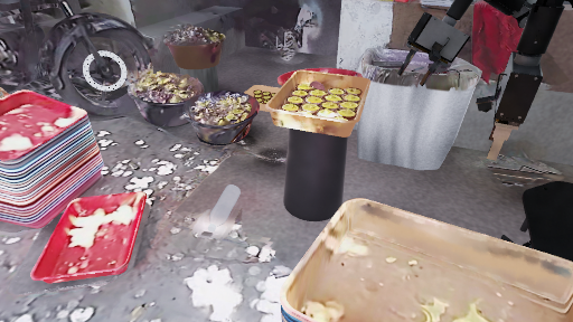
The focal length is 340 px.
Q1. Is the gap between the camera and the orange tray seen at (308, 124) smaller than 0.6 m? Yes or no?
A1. No.

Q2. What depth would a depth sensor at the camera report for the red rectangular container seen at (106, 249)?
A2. Approx. 1.29 m.

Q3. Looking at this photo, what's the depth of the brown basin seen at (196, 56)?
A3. Approx. 2.30 m.

